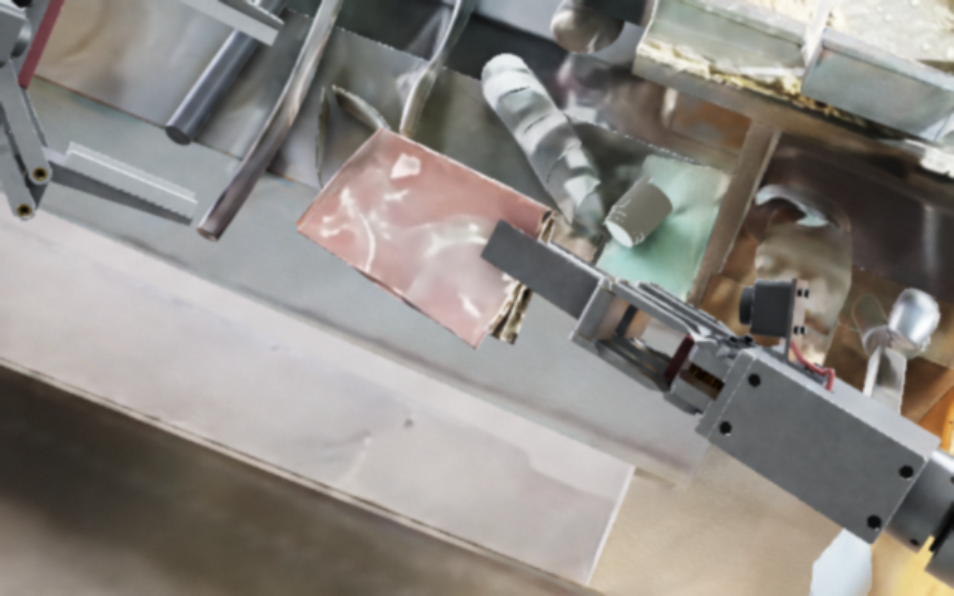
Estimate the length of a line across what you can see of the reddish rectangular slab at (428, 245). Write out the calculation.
True span: about 7.6 cm
Edge pixels: (395, 297), (476, 171)
Span in pixels = sqrt((476 - 395)^2 + (297 - 171)^2) = 150 px
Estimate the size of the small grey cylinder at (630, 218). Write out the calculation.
True span: about 5.0 cm
Edge pixels: (612, 236), (661, 190)
Span in pixels = sqrt((661 - 612)^2 + (236 - 190)^2) = 67 px
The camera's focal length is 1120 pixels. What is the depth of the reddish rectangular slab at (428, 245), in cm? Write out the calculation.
Distance from the camera = focal length * true span / span in pixels = 1120 * 7.6 / 150 = 56.7 cm
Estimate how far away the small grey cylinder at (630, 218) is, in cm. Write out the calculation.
Distance from the camera = focal length * true span / span in pixels = 1120 * 5.0 / 67 = 83.6 cm
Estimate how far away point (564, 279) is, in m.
0.51
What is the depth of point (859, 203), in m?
0.70
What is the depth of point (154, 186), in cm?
52.4
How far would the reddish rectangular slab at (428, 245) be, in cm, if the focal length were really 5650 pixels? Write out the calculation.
Distance from the camera = focal length * true span / span in pixels = 5650 * 7.6 / 150 = 286.3 cm
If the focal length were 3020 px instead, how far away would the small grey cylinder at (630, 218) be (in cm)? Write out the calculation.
Distance from the camera = focal length * true span / span in pixels = 3020 * 5.0 / 67 = 225.4 cm
